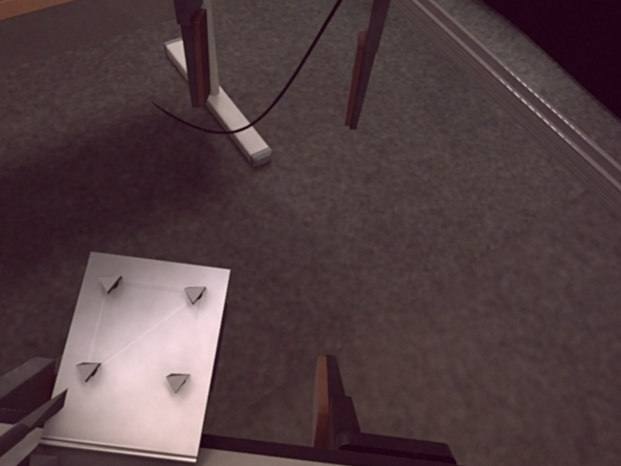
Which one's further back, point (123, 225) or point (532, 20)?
point (532, 20)
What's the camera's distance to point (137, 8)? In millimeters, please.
1004 millimeters
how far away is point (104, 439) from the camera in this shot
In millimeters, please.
91 millimeters
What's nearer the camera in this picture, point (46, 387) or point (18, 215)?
point (46, 387)
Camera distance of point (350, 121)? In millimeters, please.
273 millimeters
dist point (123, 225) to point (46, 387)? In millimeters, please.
984 millimeters
